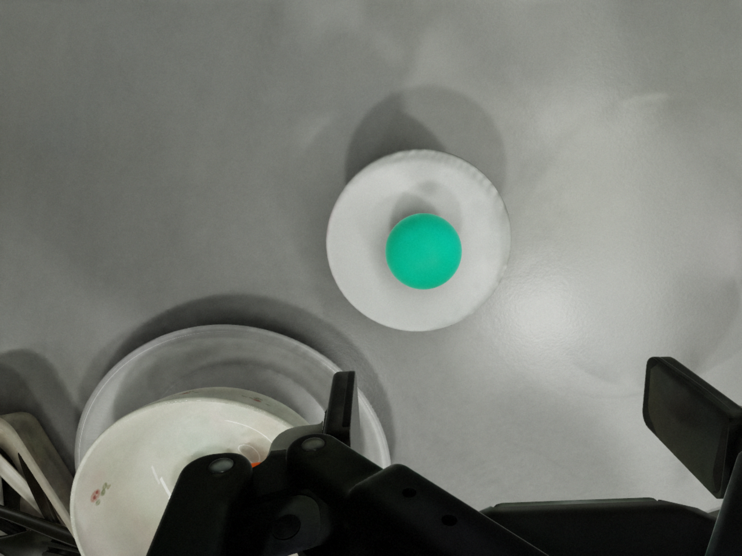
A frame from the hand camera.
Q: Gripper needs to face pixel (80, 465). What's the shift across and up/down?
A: left: 0.217 m; down: 0.117 m
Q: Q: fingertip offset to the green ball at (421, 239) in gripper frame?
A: left: 0.016 m; up: 0.028 m; forward: 0.093 m
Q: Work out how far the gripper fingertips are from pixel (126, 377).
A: 0.287 m
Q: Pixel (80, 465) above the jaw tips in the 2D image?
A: no
